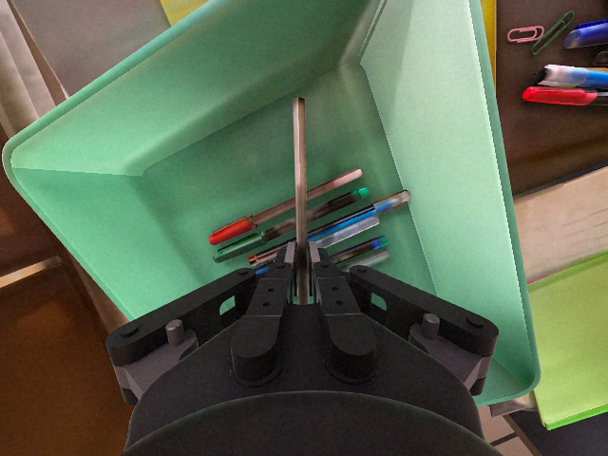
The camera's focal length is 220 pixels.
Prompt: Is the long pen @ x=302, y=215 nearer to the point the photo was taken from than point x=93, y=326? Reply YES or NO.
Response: YES

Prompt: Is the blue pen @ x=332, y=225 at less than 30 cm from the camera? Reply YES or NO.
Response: YES

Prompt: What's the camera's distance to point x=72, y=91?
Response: 16.6 cm

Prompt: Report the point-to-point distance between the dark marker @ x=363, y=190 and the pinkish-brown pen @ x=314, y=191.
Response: 3.9 cm

